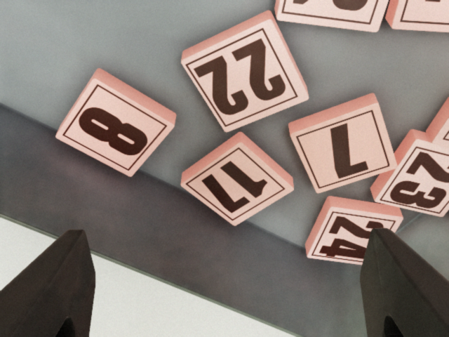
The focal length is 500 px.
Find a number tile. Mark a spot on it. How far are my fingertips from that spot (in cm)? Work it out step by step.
Where the fingertips would meet: at (228, 250), depth ≈ 9.4 cm
Number tile: at (90, 128), depth ≈ 16.9 cm
Forward = object depth - fingertip depth = 16.9 - 9.4 = 7.5 cm
Right of the fingertips ≈ -4.6 cm
Down from the fingertips ≈ -2.9 cm
Total distance = √(forward² + right² + down²) = √(7.5² + (-4.6)² + (-2.9)²) = 9.3 cm
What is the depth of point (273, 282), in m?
0.198
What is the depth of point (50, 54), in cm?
15.8
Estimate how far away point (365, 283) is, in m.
0.094
